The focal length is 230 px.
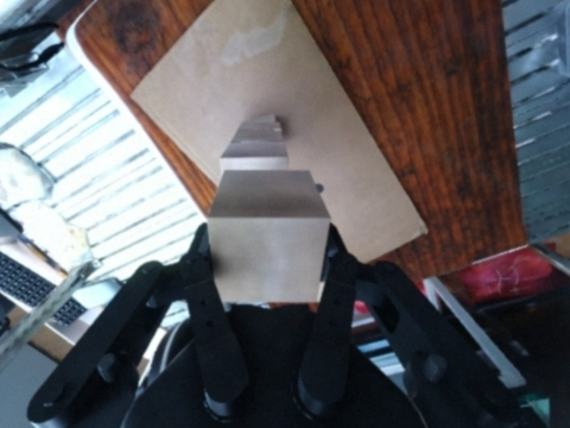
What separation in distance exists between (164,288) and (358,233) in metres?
0.48

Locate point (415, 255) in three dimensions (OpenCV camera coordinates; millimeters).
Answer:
(294, 87, 595)

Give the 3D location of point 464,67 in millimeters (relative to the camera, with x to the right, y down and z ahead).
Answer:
(286, -244, 393)

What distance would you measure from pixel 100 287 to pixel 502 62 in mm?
952

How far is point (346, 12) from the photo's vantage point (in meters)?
0.34

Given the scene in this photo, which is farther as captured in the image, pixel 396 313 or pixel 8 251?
pixel 8 251

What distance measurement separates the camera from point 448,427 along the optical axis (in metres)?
0.08

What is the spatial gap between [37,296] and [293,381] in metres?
0.86

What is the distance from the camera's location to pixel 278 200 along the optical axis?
4.88 inches

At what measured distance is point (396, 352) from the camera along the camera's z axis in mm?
109

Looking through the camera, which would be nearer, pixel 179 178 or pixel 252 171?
pixel 252 171

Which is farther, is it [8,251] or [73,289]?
[8,251]

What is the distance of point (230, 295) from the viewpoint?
0.14 metres

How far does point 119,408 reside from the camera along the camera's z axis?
0.228 feet

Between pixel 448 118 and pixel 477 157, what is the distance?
107mm

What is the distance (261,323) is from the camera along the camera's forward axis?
8.9cm

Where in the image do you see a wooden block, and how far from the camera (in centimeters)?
[289, 239], 11.8 centimeters

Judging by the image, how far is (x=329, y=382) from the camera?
6.8 centimetres
